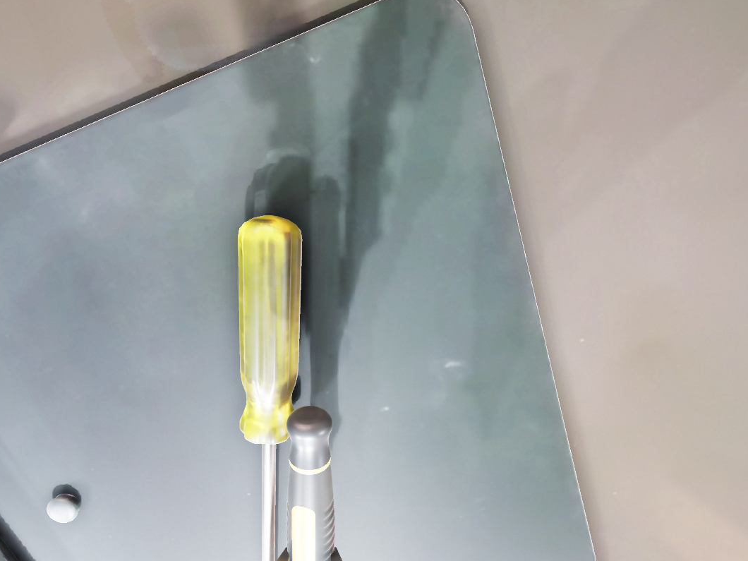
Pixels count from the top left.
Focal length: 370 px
the long yellow handled screwdriver near (274, 355) lateral side vs the fingertips ... left
remaining stroke from the fingertips to the long yellow handled screwdriver near (274, 355) ... 1.4 cm
the long yellow handled screwdriver near (274, 355) vertical offset from gripper line, tool frame ... 6.2 cm up
